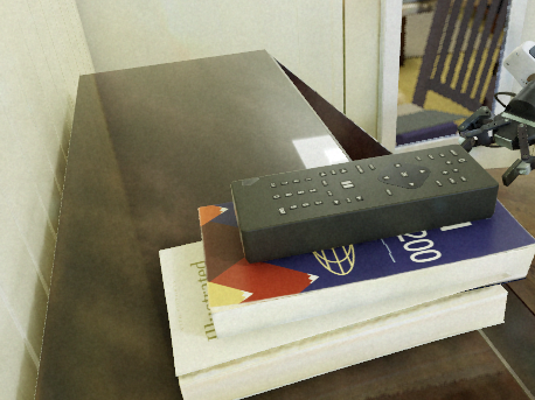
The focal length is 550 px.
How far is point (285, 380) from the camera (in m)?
0.31
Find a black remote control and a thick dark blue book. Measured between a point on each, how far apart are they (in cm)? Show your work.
Black remote control: at (322, 191), depth ≈ 33.0 cm
Thick dark blue book: at (491, 252), depth ≈ 31.3 cm
Offset in the image plane ≈ 10.2 cm
Depth offset = 33.0 - 31.3 = 1.7 cm
Total distance = √(offset in the image plane² + depth offset²) = √(10.2² + 1.7²) = 10.3 cm
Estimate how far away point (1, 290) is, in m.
0.38
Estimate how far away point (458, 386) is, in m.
0.30
